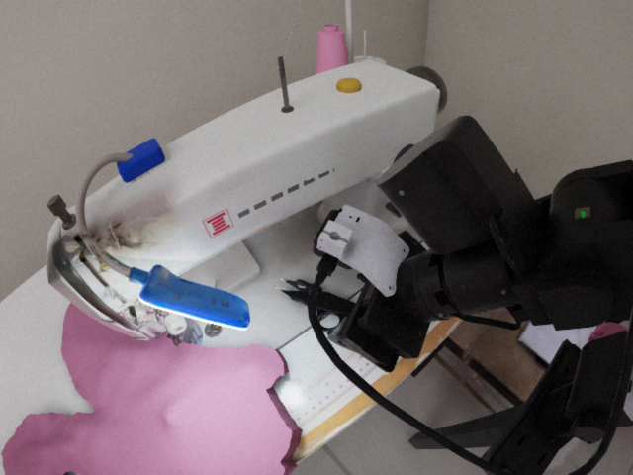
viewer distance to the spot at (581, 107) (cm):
89.7
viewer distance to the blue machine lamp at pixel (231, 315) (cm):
19.2
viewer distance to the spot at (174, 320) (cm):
23.7
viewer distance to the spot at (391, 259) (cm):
24.2
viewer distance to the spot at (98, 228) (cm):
19.2
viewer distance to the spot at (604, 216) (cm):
9.9
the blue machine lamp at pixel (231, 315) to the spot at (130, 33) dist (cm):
93.7
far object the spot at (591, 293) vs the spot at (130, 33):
spot at (130, 33)
